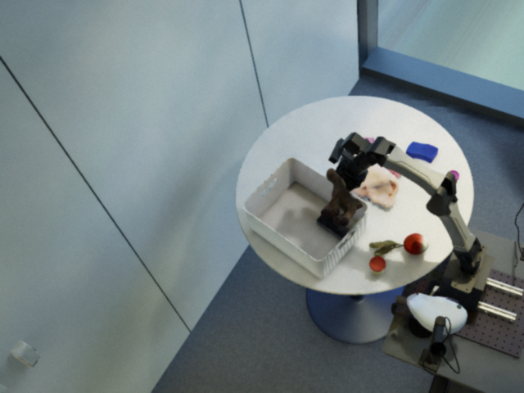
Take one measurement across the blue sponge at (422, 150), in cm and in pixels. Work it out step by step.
True size: about 11.6 cm
Edges: (407, 146), (436, 155)
Size in the image = sqrt((436 - 407)^2 + (155 - 146)^2) = 30 px
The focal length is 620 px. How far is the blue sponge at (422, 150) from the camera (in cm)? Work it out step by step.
Depth = focal length * true size / size in the image = 620 * 11.6 / 30 = 239.7 cm
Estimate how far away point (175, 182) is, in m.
2.662
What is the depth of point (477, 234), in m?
2.490
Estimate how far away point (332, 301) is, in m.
3.343
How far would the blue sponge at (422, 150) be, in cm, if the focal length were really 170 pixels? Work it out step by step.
Depth = focal length * true size / size in the image = 170 * 11.6 / 30 = 65.7 cm
